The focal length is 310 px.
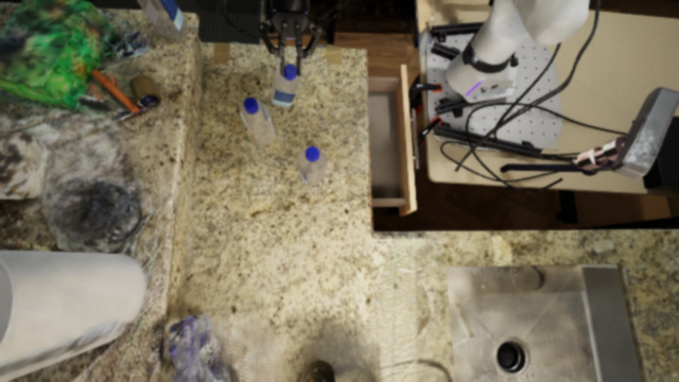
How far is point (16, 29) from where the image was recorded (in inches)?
25.71

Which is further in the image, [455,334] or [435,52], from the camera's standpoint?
[435,52]

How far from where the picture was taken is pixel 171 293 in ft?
2.268

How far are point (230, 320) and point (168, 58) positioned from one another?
0.662m

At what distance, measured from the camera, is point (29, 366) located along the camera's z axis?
1.379 ft

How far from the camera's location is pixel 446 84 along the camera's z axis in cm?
101.5

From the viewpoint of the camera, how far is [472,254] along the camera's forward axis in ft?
2.721

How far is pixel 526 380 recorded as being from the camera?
36.00 inches

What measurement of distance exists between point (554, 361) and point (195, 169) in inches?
46.76

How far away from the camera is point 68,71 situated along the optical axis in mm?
674

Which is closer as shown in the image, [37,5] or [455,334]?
[37,5]

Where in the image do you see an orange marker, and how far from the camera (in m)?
(129, 105), 0.709 m

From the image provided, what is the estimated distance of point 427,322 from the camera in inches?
30.79

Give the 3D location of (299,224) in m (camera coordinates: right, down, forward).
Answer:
(-0.105, 0.088, 0.811)

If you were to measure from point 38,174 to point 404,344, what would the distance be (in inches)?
35.65

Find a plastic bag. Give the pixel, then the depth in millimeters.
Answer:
(190, 335), 571 millimeters

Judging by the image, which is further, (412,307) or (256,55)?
(256,55)

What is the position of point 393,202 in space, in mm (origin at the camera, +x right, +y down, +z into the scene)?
(159, 33, 911)

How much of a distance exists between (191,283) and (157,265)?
127 mm
